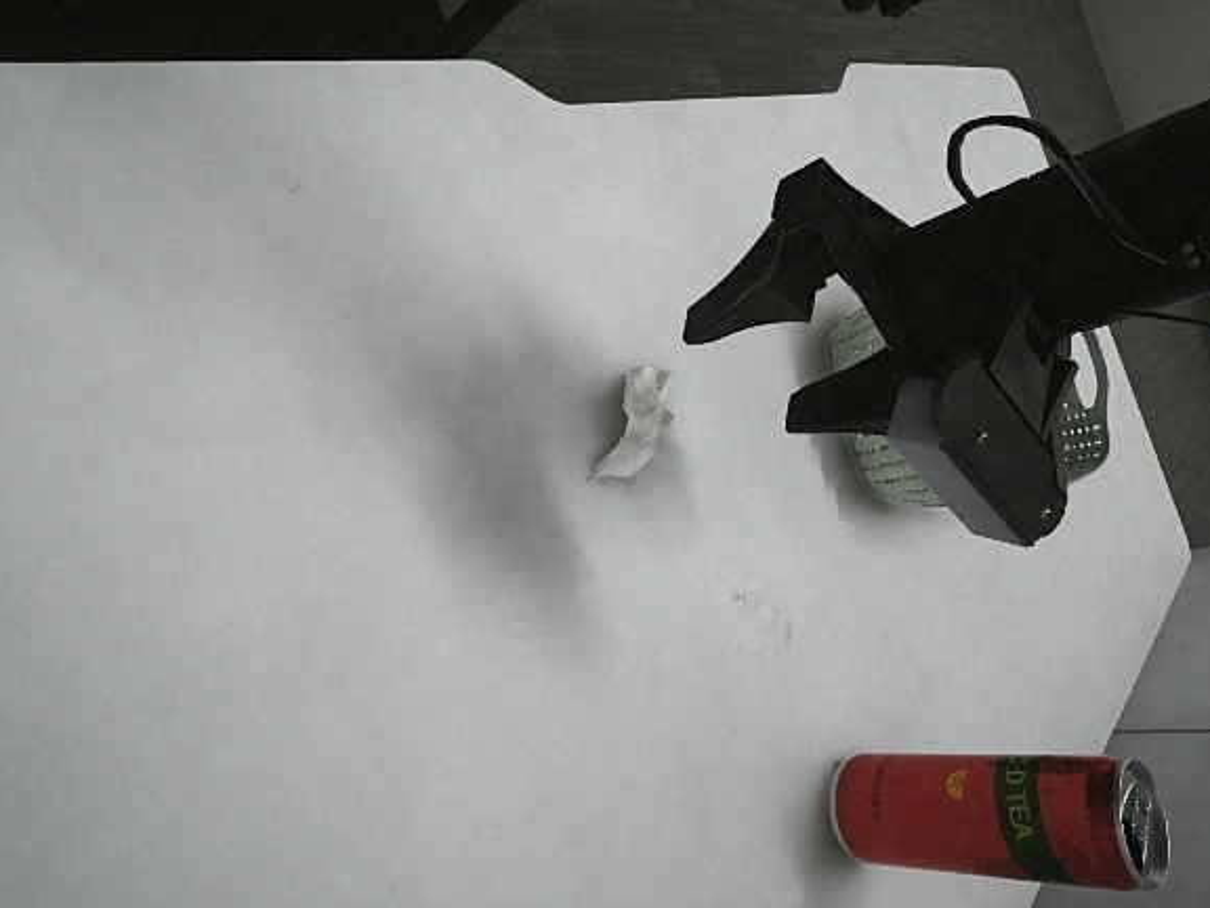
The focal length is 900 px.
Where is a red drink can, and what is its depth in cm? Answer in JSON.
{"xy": [1106, 824], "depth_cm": 38.3}
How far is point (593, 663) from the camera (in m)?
0.397
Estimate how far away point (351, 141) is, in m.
0.374
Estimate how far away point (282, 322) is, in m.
0.334
